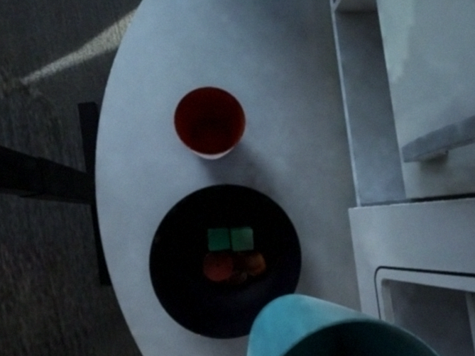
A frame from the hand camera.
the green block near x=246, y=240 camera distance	390 millimetres
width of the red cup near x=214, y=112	88 millimetres
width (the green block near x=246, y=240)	26 millimetres
